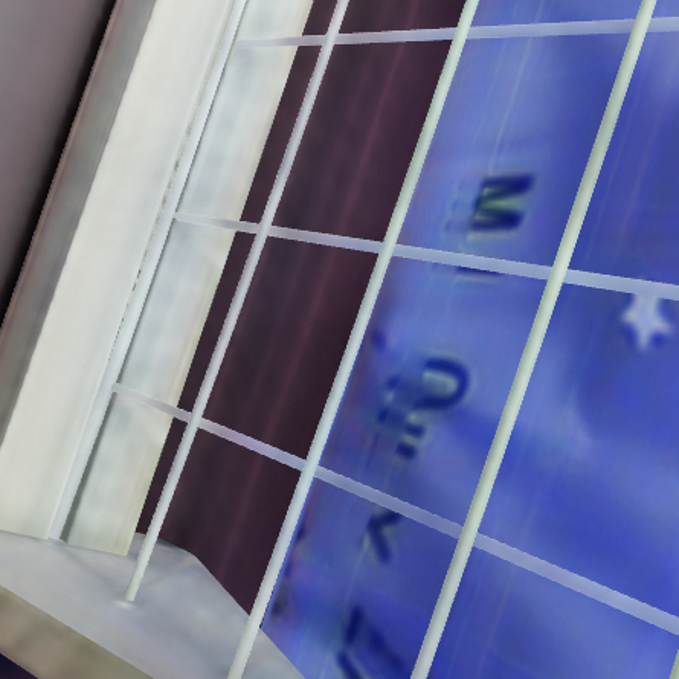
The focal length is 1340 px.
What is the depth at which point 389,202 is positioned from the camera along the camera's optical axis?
1.461 feet

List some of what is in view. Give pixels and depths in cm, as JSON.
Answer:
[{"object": "white wire grid display rack", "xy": [154, 640], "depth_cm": 28.8}]

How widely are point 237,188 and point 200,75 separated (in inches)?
1.31

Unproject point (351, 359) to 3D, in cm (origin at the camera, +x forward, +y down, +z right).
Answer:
(28.1, 0.4, 0.2)

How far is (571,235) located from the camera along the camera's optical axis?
0.243m

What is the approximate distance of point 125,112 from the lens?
0.345 metres

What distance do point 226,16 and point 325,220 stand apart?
8.8 centimetres

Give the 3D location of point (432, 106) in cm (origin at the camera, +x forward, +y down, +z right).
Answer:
(28.4, -5.0, 2.0)

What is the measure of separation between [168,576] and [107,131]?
119 millimetres

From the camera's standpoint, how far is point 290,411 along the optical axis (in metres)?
0.435

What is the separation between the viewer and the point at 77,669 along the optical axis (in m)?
0.269

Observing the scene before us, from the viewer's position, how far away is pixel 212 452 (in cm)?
42.0

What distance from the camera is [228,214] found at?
0.369 m

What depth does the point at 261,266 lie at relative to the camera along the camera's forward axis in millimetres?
419
